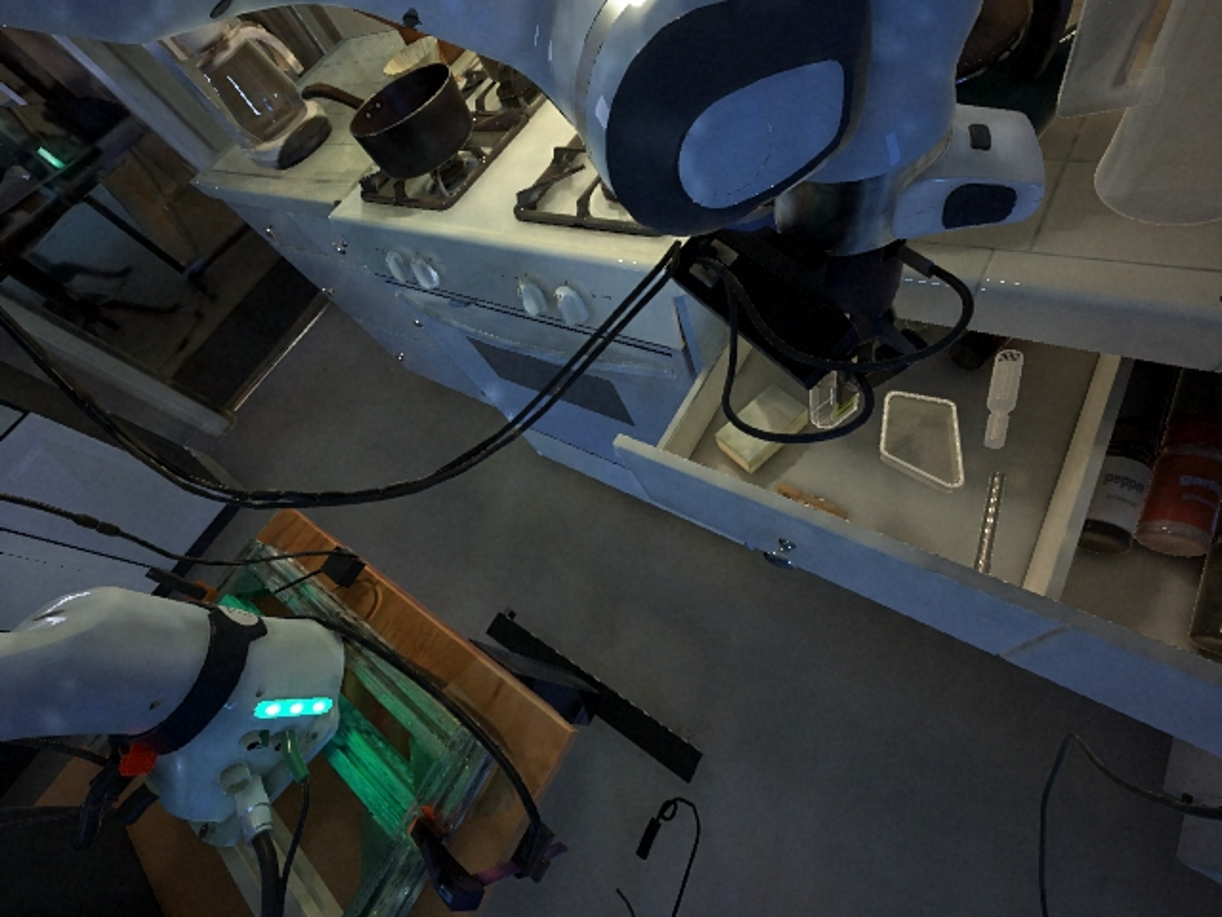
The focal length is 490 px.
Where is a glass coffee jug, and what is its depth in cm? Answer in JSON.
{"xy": [235, 79], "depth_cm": 98.5}
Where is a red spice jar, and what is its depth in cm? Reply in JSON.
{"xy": [1184, 509], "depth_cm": 40.4}
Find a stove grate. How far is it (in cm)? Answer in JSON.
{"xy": [514, 127], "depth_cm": 82.6}
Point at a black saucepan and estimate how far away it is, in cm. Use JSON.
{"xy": [415, 140], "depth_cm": 75.0}
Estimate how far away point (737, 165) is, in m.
0.203
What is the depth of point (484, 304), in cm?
85.4
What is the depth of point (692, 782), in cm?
111.4
